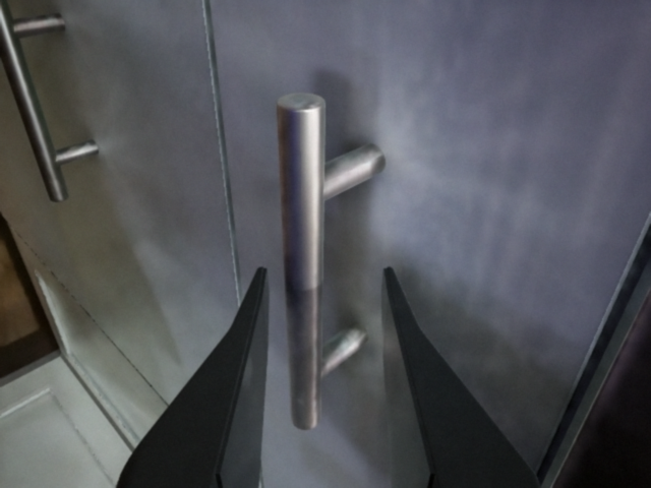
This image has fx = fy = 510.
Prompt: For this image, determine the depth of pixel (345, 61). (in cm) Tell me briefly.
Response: Pixel (345, 61) has a depth from the camera of 14.9cm.

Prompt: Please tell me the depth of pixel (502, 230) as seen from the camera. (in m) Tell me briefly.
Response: Pixel (502, 230) is at a depth of 0.134m.

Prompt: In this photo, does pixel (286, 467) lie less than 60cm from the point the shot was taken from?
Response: yes

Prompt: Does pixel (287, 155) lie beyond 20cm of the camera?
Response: no

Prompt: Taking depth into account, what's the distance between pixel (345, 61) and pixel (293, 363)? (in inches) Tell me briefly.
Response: In the real scene, pixel (345, 61) and pixel (293, 363) are separated by 3.9in, point to point.

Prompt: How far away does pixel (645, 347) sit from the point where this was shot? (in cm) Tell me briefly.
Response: Pixel (645, 347) appears at a camera distance of 11.0cm.

